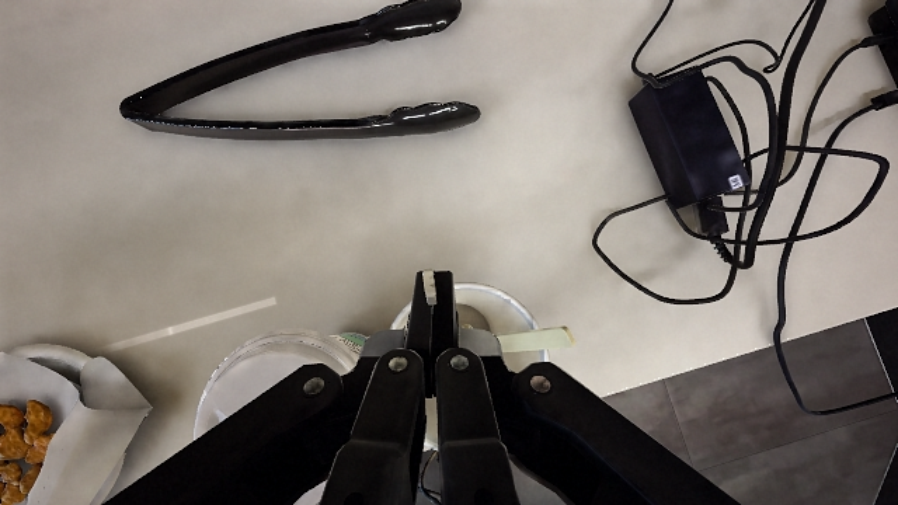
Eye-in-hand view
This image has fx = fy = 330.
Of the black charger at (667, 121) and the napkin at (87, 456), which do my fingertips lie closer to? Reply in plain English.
The black charger is nearest.

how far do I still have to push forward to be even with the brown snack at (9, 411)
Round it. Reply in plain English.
6 cm along the approach axis.

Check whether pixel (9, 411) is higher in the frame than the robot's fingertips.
No.

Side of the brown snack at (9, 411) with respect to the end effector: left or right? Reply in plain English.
Pretty sure it's left.

